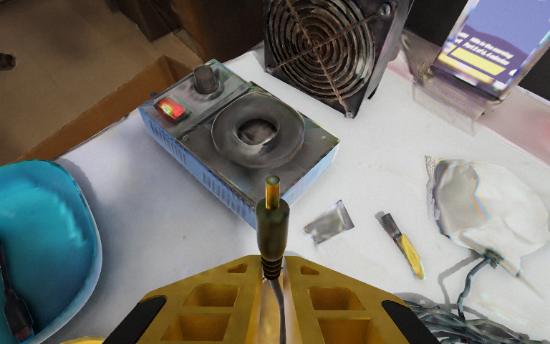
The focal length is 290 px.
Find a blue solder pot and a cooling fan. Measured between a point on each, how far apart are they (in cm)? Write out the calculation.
Blue solder pot: at (224, 135), depth ≈ 21.3 cm
Cooling fan: at (349, 54), depth ≈ 24.5 cm
Gap across the image ≈ 12.5 cm
Depth gap = 24.5 - 21.3 = 3.2 cm
Total distance = sqrt(gap across the image^2 + depth gap^2) = sqrt(12.5^2 + 3.2^2) = 12.9 cm
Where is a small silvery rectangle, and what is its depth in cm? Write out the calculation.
Pixel: (324, 229)
Edge pixels: (321, 214), (337, 235)
Size in the image = sqrt((337 - 321)^2 + (235 - 214)^2) = 26 px
Physical size ≈ 2.1 cm
Distance from the camera = focal length * physical size / size in the image = 290 * 2.1 / 26 = 23.4 cm
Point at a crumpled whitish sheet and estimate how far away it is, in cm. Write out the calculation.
Pixel: (457, 195)
Edge pixels: (459, 245), (505, 167)
Size in the image = sqrt((505 - 459)^2 + (245 - 167)^2) = 91 px
Physical size ≈ 7.5 cm
Distance from the camera = focal length * physical size / size in the image = 290 * 7.5 / 91 = 23.9 cm
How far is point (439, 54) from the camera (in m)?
0.294
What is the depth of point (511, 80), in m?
0.261
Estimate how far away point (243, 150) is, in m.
0.206
